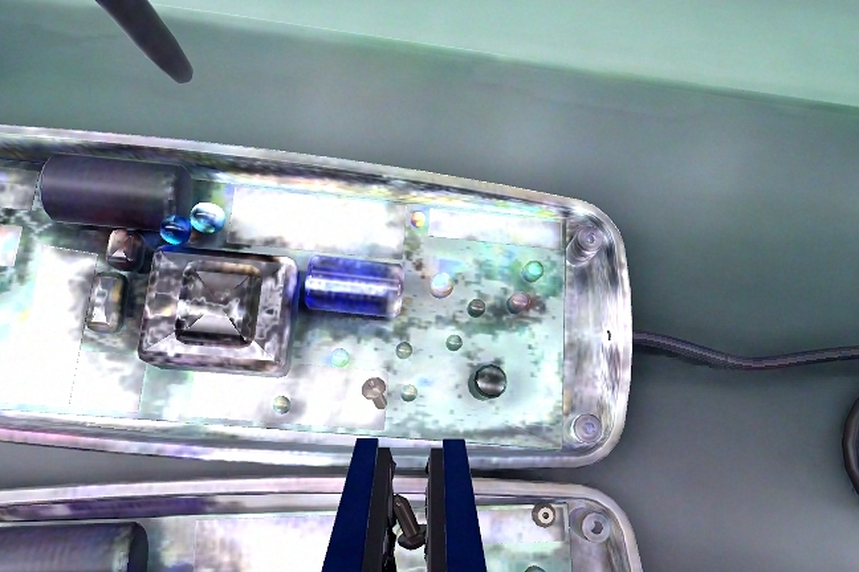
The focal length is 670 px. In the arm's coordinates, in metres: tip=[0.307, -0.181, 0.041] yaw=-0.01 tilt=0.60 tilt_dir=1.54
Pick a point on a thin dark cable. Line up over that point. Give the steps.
Thin dark cable: pixel (721, 360)
Going straight down, the gripper lands at: (413, 493)
Offset right in the image ≈ 0.081 m
Offset up in the image ≈ 0.032 m
Image right, in the arm's axes = (cos(yaw), sin(yaw)) = (cos(-0.01), sin(-0.01)) = (1.000, -0.010)
Image up, in the arm's axes = (-sin(yaw), cos(yaw)) = (0.010, 1.000)
Move = offset right × image right + offset up × image up = 0.081 × (1.000, -0.010) + 0.032 × (0.010, 1.000) = (0.081, 0.031) m
Goal = tip + move = (0.307, -0.181) + (0.081, 0.031) = (0.388, -0.150) m
Distance to move = √(0.081² + 0.031²) = 0.087 m
Already lined up (within 0.02 m)? 0.087 ≥ 0.02, so no
